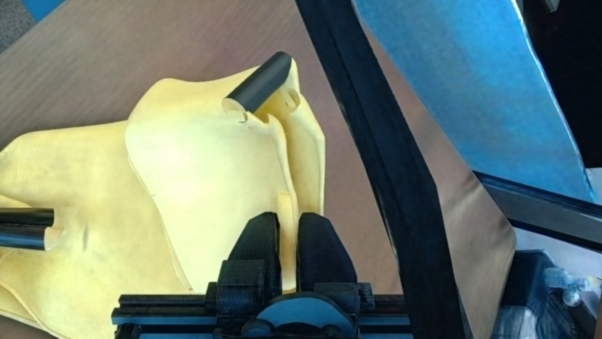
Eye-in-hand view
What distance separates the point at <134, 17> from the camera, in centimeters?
approximately 29.8 cm
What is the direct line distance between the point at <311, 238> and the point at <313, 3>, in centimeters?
approximately 13.1 cm
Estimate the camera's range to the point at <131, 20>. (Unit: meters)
approximately 0.297 m
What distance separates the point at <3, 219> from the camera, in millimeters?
approximately 221 mm
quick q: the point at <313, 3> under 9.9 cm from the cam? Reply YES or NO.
YES
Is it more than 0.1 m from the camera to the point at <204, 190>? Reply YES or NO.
YES
